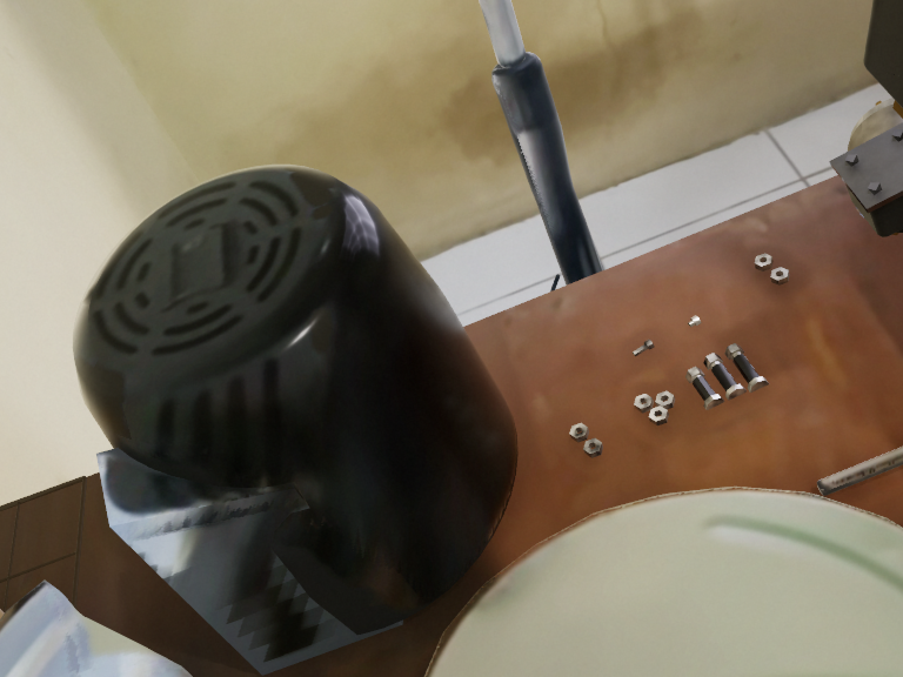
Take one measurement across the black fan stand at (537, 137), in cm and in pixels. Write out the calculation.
Physical size ≈ 4.0 cm
Edges: (515, 145), (561, 129)
Size in pixels = sqrt((561 - 515)^2 + (145 - 129)^2) = 49 px
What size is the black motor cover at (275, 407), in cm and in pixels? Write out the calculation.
Physical size ≈ 18.1 cm
Edges: (137, 223), (425, 607)
Size in pixels = sqrt((425 - 137)^2 + (607 - 223)^2) = 480 px
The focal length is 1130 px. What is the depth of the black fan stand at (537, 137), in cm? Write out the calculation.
Depth = focal length * physical size / size in pixels = 1130 * 4.0 / 49 = 92.2 cm
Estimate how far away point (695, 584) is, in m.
0.377
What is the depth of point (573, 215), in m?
0.980
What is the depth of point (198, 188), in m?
0.429
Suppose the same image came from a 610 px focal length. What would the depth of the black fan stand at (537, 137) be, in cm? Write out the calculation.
Depth = focal length * physical size / size in pixels = 610 * 4.0 / 49 = 49.8 cm
